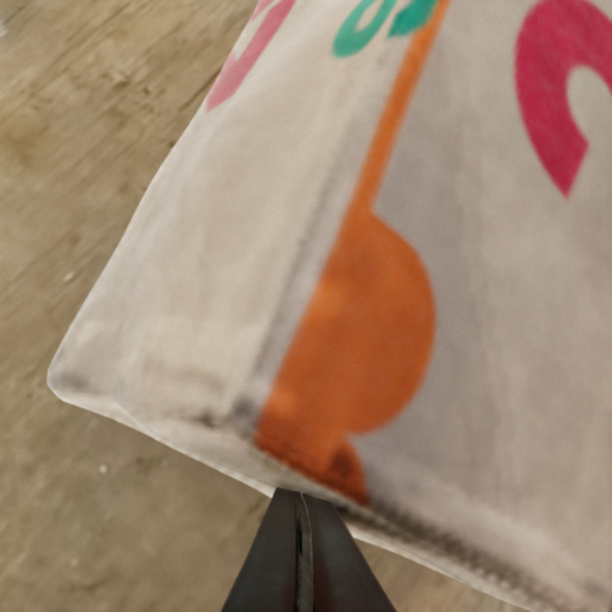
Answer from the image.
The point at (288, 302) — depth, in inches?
3 inches
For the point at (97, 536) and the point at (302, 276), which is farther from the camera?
the point at (97, 536)
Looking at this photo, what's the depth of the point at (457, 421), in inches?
3 inches
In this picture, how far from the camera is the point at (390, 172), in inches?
3 inches
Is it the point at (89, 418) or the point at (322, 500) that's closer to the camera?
the point at (322, 500)
